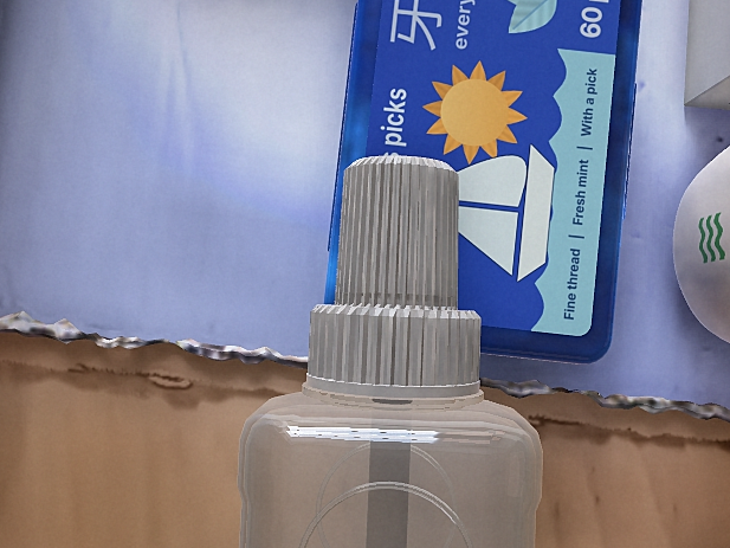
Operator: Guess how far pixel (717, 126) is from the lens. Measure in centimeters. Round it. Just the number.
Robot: 17
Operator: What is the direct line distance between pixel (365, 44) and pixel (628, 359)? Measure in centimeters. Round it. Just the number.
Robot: 9
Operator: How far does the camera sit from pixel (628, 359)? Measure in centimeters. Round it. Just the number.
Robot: 16
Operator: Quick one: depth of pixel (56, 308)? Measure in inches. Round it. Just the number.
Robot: 7
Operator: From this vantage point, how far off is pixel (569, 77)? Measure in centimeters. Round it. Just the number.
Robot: 14
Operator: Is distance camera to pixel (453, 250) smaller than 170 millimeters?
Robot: yes
